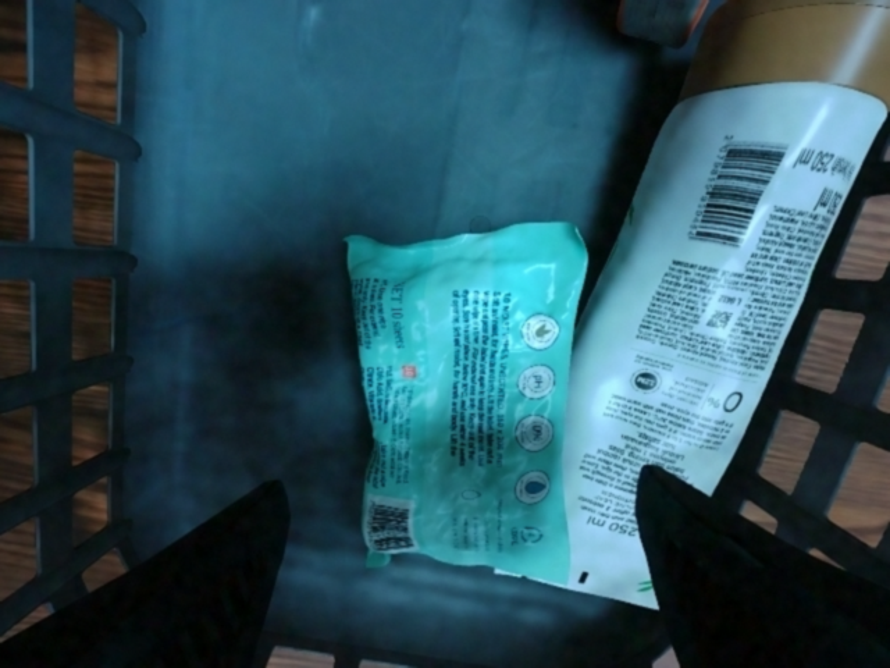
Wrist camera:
What is the distance that the fingertips are from the green wet wipes packet at (498, 369) (mm)? Digits only. 42
What is the distance that the fingertips are from point (529, 285) (mm)? Digits only. 65
What is the distance that the fingertips are from point (473, 75) (mm)? Digits only. 134
What is the distance that the fingertips are from point (704, 354) (mm)? Digits only. 84
